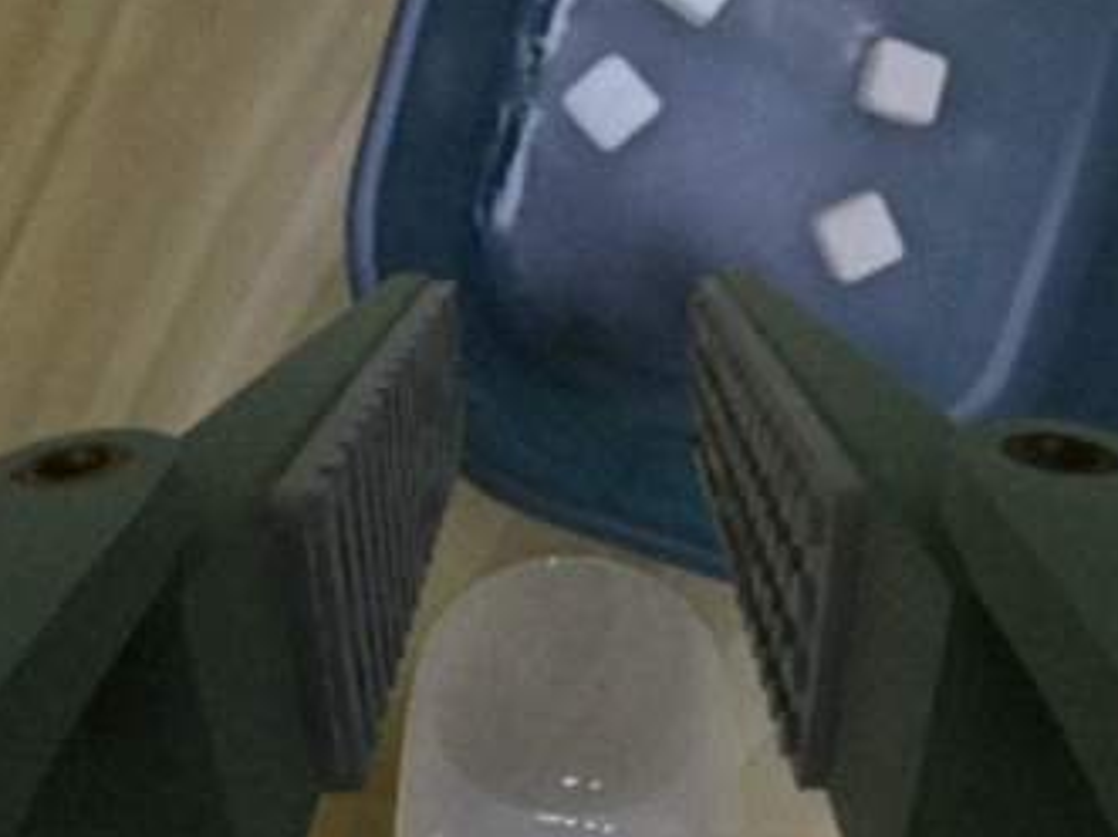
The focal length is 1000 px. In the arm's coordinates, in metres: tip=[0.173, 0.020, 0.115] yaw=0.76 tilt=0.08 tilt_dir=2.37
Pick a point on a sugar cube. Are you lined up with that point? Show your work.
Sugar cube: pixel (890, 69)
Where the gripper would land: (578, 282)
Offset right in the image ≈ 0.067 m
Offset up in the image ≈ 0.048 m
Image right, in the arm's axes = (cos(yaw), sin(yaw)) = (cos(0.76), sin(0.76)) = (0.725, 0.689)
Image up, in the arm's axes = (-sin(yaw), cos(yaw)) = (-0.689, 0.725)
Move = offset right × image right + offset up × image up = 0.067 × (0.725, 0.689) + 0.048 × (-0.689, 0.725) = (0.016, 0.081) m
Goal = tip + move = (0.173, 0.020) + (0.016, 0.081) = (0.189, 0.101) m
Length of the move = √(0.016² + 0.081²) = 0.083 m
Lined up (within 0.02 m)? 0.083 ≥ 0.02, so no
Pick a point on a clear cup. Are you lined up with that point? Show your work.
Clear cup: pixel (589, 811)
Where the gripper would land: (578, 282)
Offset right in the image ≈ 0.001 m
Offset up in the image ≈ -0.076 m
Image right, in the arm's axes = (cos(yaw), sin(yaw)) = (cos(0.76), sin(0.76)) = (0.725, 0.689)
Image up, in the arm's axes = (-sin(yaw), cos(yaw)) = (-0.689, 0.725)
Move = offset right × image right + offset up × image up = 0.001 × (0.725, 0.689) + (-0.076) × (-0.689, 0.725) = (0.053, -0.054) m
Goal = tip + move = (0.173, 0.020) + (0.053, -0.054) = (0.226, -0.034) m
Length of the move = √(0.053² + (-0.054)²) = 0.076 m
Lined up (within 0.02 m)? 0.076 ≥ 0.02, so no
